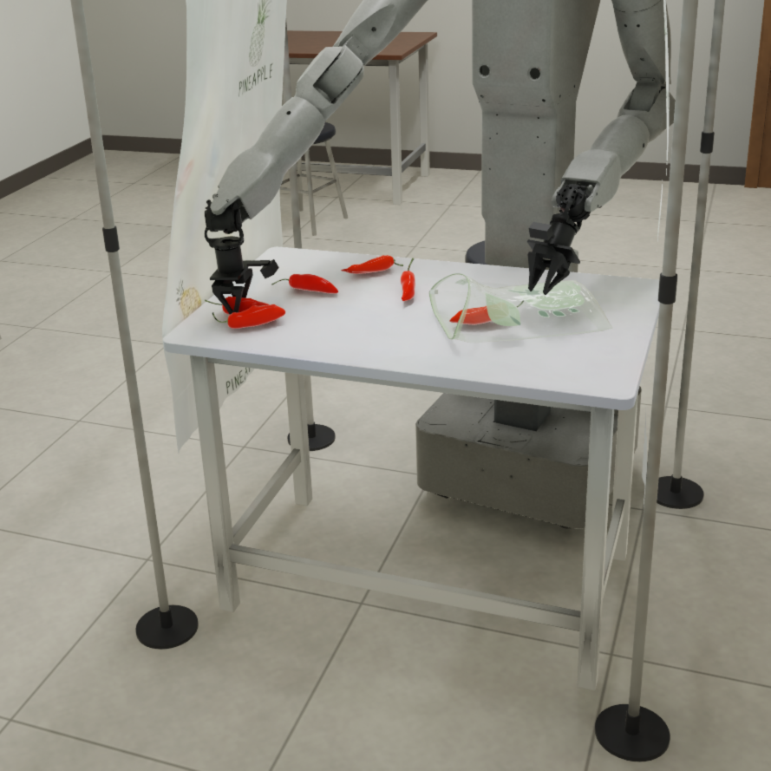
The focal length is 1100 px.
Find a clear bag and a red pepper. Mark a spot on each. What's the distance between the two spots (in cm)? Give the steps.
Clear bag: pixel (537, 321), depth ≈ 226.2 cm
Red pepper: pixel (269, 314), depth ≈ 240.0 cm
Offset in the image plane ≈ 55.8 cm
Depth offset = 240.0 − 226.2 = 13.8 cm
Distance = √(offset in the image plane² + depth offset²) = √(55.8² + 13.8²) = 57.5 cm
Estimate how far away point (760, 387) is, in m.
3.577
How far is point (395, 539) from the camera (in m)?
2.928
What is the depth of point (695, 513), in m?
2.961
